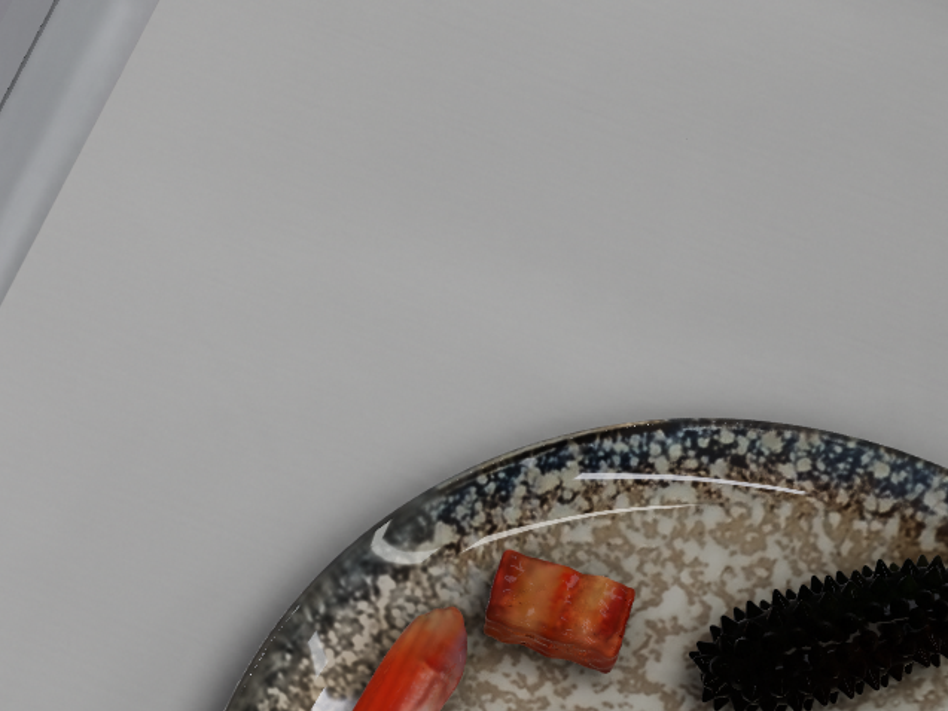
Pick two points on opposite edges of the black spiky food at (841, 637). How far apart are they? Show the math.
Physical size ≈ 3.1 cm
Edges: (824, 578), (857, 694)
Apparent size = √((857 - 824)² + (694 - 578)²) = 121 px
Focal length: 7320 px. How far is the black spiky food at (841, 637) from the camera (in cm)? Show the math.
Depth = focal length · physical size / apparent size = 7320 · 3.1 / 121 = 187.5 cm
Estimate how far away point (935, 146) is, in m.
1.95
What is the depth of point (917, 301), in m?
1.93
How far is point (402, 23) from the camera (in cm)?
196.6
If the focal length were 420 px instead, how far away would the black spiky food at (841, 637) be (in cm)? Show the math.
Depth = focal length · physical size / apparent size = 420 · 3.1 / 121 = 10.8 cm
